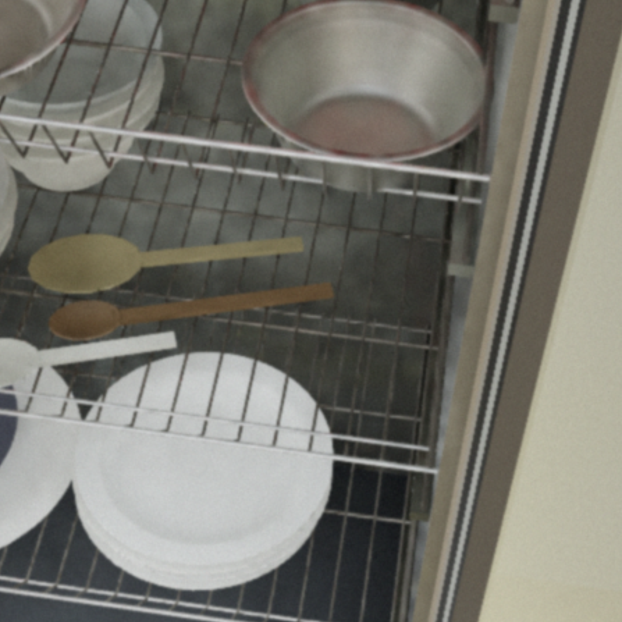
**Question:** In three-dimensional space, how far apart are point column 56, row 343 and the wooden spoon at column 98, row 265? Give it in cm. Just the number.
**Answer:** 43.4

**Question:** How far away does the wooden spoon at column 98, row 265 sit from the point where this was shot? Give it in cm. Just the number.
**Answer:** 117.0

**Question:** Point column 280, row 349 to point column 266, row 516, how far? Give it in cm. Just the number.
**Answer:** 32.1

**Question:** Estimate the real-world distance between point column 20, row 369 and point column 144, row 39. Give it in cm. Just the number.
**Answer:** 27.8

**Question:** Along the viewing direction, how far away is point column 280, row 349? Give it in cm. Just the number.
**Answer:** 154.1

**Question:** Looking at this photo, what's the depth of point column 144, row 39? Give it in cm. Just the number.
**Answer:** 116.3

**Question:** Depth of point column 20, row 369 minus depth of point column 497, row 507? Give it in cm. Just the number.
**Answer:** 18.2

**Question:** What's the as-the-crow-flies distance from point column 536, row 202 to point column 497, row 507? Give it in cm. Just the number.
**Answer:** 26.2

